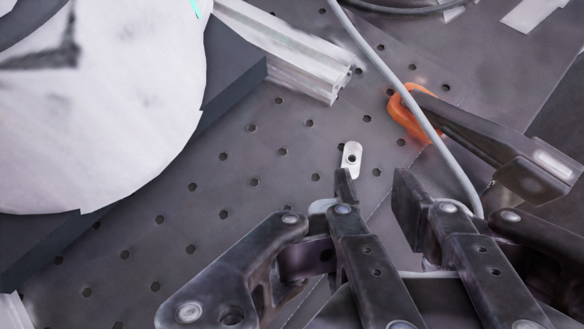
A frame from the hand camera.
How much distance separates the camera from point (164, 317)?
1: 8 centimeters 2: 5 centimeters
1
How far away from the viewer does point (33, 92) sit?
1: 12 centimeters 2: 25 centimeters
1
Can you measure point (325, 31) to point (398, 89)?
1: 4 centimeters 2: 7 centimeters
2
